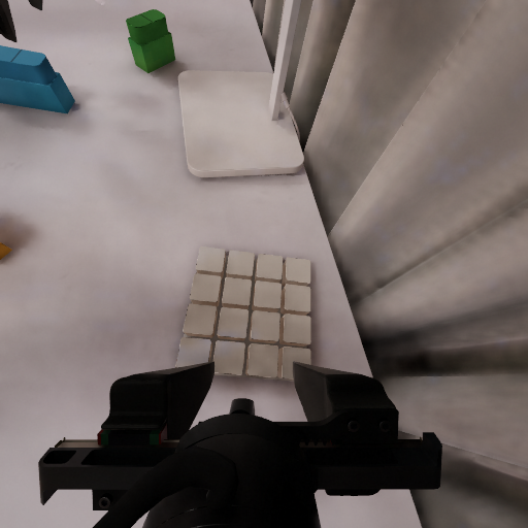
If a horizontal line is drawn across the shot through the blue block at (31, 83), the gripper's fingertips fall below it.
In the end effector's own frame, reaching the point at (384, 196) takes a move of 14.2 cm to the right, 15.0 cm up and 8.3 cm forward.
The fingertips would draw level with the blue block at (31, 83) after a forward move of 13.1 cm.
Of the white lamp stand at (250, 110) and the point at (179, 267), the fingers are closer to the point at (179, 267).
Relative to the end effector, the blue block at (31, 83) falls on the left.
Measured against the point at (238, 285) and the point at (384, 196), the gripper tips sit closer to the point at (238, 285).
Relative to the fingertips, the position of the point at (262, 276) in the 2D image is higher.
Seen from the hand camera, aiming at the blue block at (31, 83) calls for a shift up.
